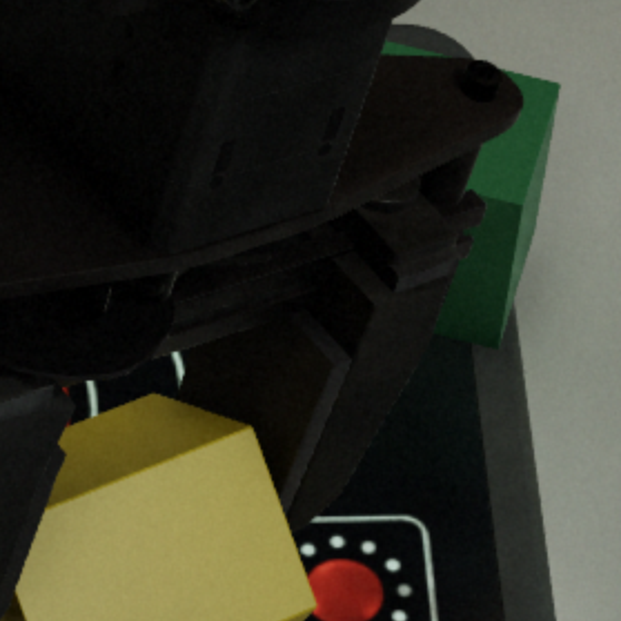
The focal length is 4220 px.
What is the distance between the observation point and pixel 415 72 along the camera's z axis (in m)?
0.537

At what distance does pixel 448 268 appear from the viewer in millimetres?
537

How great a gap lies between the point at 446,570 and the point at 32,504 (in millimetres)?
170

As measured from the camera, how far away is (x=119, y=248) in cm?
49.9

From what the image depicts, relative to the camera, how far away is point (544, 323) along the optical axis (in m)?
0.712

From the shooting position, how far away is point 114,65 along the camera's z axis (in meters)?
0.495

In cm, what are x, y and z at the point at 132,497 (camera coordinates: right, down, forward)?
(-2.3, 2.4, 54.1)

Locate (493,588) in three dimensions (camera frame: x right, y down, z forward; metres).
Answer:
(0.029, 0.044, 0.675)

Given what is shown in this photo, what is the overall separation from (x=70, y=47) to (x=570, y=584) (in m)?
0.207

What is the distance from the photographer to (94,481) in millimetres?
541

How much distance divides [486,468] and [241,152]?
20.4cm

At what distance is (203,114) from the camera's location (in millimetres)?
485

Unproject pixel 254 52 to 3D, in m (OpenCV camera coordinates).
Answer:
(-0.006, -0.029, 0.481)

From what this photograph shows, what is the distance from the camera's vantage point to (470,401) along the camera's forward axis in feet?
2.287

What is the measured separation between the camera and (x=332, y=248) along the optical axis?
536 millimetres
